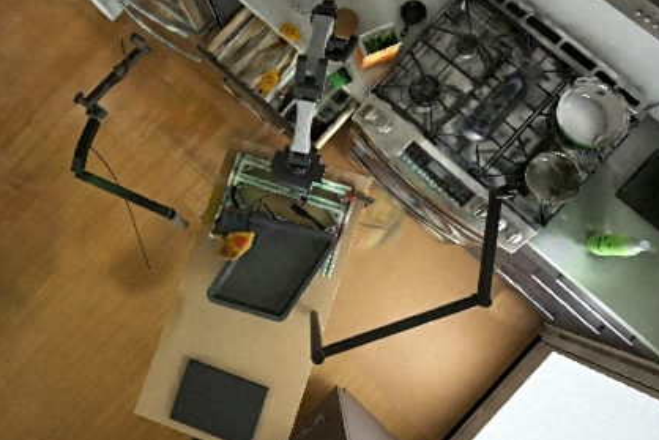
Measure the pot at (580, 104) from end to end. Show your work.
Actual span ≈ 23.2 cm
Opposite edges: (564, 94), (613, 143)
Span in pixels = sqrt((613 - 564)^2 + (143 - 94)^2) = 69 px
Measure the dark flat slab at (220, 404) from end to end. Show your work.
Actual span ≈ 34.1 cm
Opposite edges: (178, 388), (259, 419)
Span in pixels = sqrt((259 - 178)^2 + (419 - 388)^2) = 87 px
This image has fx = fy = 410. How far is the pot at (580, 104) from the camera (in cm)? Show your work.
Distance from the camera = focal length * actual span / span in pixels = 410 * 23.2 / 69 = 137.9 cm
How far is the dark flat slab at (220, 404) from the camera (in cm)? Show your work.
Distance from the camera = focal length * actual span / span in pixels = 410 * 34.1 / 87 = 160.7 cm
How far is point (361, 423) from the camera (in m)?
1.943
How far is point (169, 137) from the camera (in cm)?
253.2
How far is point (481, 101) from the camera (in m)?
1.457
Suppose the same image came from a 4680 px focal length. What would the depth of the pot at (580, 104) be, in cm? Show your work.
Distance from the camera = focal length * actual span / span in pixels = 4680 * 23.2 / 69 = 1573.6 cm
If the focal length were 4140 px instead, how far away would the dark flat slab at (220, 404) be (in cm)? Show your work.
Distance from the camera = focal length * actual span / span in pixels = 4140 * 34.1 / 87 = 1622.7 cm
